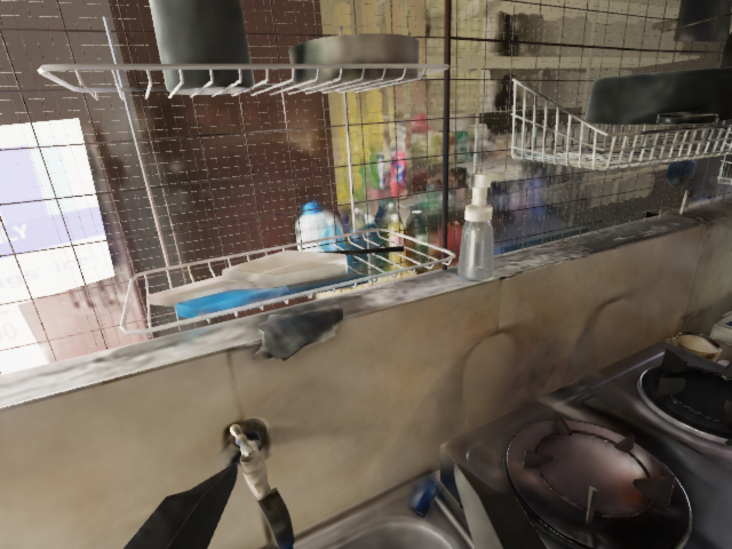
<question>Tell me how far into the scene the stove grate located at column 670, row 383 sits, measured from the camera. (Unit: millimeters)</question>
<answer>674 millimeters.</answer>
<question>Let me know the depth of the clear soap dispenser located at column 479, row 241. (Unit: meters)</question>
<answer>0.628 meters.</answer>
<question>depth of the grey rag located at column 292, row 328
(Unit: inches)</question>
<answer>19.3 inches.</answer>
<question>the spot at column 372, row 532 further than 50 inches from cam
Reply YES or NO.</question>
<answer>NO.</answer>
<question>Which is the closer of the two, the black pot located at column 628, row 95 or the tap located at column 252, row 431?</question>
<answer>The tap.</answer>
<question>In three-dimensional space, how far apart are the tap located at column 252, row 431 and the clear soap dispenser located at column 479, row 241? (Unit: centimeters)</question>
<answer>43.3 centimeters.</answer>
